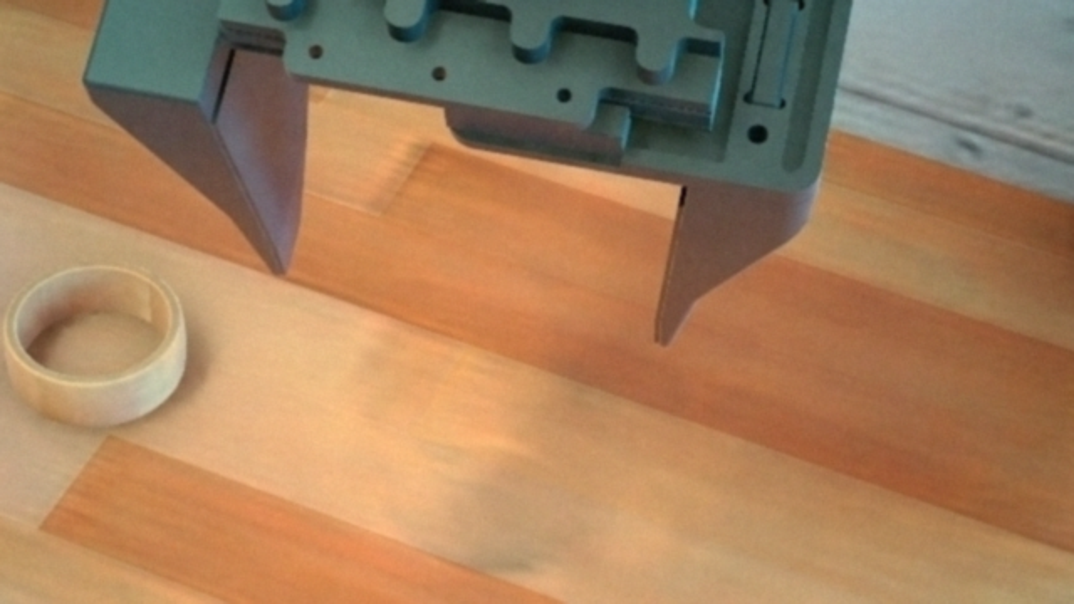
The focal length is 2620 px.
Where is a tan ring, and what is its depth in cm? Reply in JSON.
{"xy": [91, 286], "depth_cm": 59.9}
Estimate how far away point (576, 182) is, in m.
0.644
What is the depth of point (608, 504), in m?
0.571
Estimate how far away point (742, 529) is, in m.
0.568
